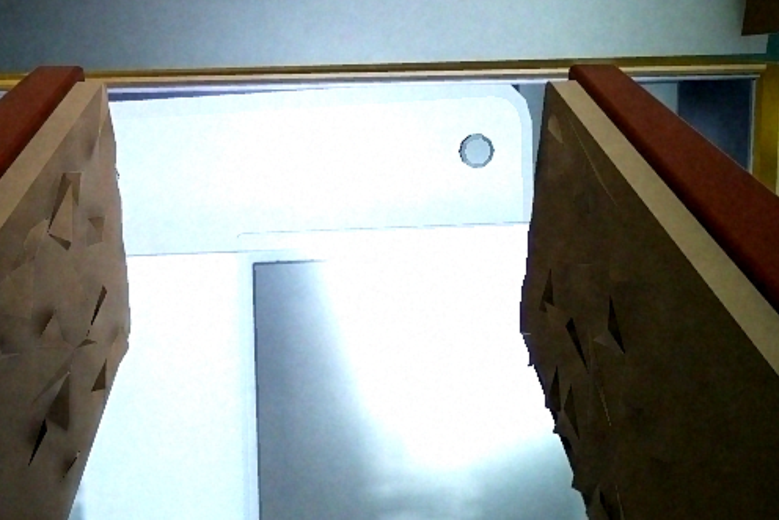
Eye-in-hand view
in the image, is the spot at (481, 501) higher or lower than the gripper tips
lower
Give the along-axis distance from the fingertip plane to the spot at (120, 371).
~6.7cm
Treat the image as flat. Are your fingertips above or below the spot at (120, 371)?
above
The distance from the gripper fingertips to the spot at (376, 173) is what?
~10.7cm
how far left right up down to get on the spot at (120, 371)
3.7cm left and 6.8cm down
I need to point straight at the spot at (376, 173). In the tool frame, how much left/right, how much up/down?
1.2cm right and 4.3cm down
